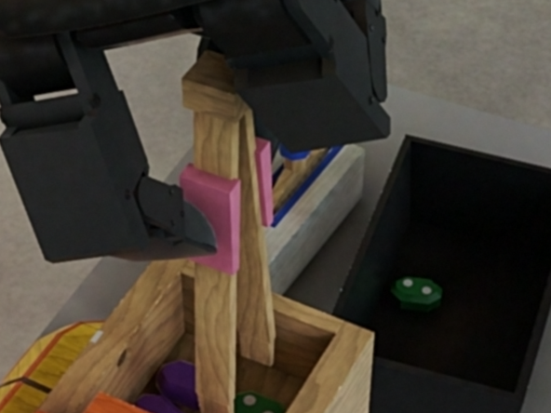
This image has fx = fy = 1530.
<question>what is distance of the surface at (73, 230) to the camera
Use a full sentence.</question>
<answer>The depth of the surface at (73, 230) is 0.377 meters.</answer>
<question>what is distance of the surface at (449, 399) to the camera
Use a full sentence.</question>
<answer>The depth of the surface at (449, 399) is 0.589 meters.</answer>
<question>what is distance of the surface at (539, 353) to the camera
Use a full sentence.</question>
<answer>The depth of the surface at (539, 353) is 0.657 meters.</answer>
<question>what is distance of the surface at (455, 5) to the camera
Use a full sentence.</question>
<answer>The depth of the surface at (455, 5) is 2.010 meters.</answer>
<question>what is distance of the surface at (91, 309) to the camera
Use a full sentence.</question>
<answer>The depth of the surface at (91, 309) is 0.674 meters.</answer>
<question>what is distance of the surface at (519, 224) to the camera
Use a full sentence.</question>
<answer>The depth of the surface at (519, 224) is 0.683 meters.</answer>
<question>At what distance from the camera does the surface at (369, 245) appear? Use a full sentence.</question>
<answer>The surface at (369, 245) has a depth from the camera of 0.633 meters.</answer>
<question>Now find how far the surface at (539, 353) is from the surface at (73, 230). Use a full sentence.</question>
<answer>The estimated distance from the surface at (539, 353) to the surface at (73, 230) is 0.329 meters.</answer>
